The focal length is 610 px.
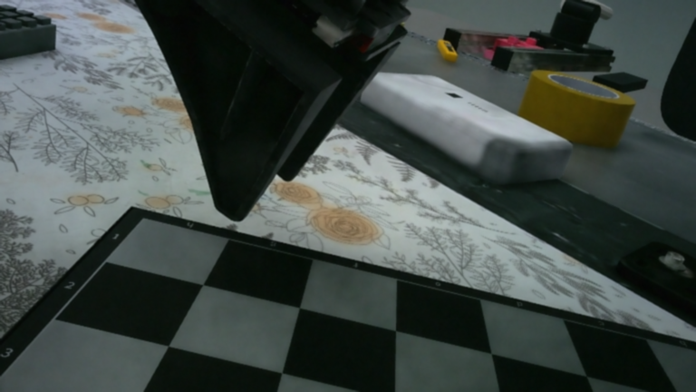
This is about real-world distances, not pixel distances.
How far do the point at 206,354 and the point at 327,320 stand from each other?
0.047 m

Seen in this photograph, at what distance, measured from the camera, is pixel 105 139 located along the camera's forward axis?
36.9 centimetres

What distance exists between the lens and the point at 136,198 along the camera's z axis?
0.312 meters

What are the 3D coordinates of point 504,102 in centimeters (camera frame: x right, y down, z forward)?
(18.6, -11.2, 73.2)

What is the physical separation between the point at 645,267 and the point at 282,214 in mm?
218

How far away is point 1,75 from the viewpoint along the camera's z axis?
42.5 centimetres

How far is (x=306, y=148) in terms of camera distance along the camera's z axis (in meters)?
0.276

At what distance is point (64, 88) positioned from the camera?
431mm

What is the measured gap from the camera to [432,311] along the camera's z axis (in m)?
0.241

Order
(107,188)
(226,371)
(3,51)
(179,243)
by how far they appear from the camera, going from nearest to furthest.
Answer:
1. (226,371)
2. (179,243)
3. (107,188)
4. (3,51)

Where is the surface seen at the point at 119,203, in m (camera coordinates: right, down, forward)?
(-0.113, 0.004, 0.303)

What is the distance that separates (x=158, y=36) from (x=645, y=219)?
400 mm

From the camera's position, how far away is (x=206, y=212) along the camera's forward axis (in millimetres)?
315

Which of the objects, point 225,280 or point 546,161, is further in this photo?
point 546,161

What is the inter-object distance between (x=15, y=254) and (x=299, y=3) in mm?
152

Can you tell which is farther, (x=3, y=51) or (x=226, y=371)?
(x=3, y=51)

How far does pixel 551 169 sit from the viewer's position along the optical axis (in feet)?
1.595

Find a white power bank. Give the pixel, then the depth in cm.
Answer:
[474,122], 48.5 cm
